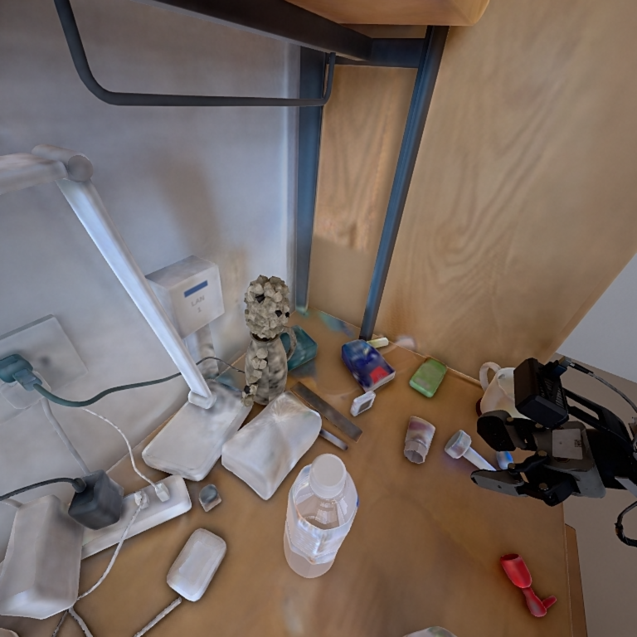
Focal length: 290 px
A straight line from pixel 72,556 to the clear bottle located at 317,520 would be 10.7 inches long.
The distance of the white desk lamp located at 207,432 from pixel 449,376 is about 18.4 inches.
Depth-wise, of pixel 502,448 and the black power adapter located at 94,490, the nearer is the black power adapter located at 94,490.
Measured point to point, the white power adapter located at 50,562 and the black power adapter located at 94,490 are 2.3 inches apart.
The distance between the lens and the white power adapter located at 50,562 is 10.5 inches.
